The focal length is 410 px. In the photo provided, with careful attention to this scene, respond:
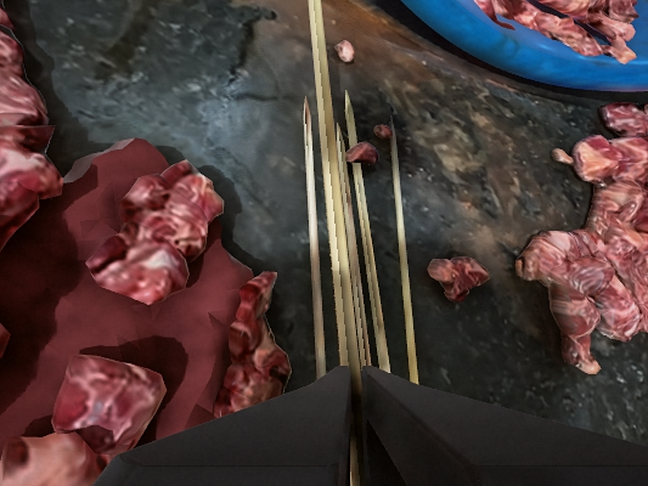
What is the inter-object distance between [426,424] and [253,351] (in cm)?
13.2

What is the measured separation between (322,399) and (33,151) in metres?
0.141

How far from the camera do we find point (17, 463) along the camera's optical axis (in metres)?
0.098

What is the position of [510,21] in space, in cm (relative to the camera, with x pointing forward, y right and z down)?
(28.4, 13.0, -15.5)

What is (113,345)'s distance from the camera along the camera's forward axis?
0.134m

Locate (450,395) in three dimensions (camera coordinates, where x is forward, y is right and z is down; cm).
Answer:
(6.0, 1.9, 2.2)

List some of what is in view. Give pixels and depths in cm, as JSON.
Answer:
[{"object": "loose bamboo skewer", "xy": [324, 100], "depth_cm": 13.8}]

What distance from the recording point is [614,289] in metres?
0.231

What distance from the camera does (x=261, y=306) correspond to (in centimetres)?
17.1

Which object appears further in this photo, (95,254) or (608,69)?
(608,69)

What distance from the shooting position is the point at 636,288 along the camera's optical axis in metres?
0.244

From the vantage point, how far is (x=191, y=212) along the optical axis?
167mm

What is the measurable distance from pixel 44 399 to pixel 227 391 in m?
0.057

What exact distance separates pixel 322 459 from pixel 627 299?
0.261m

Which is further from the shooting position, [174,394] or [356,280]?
[356,280]

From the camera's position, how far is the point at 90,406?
114 millimetres

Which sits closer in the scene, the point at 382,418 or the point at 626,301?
the point at 382,418

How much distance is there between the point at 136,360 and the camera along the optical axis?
139 mm
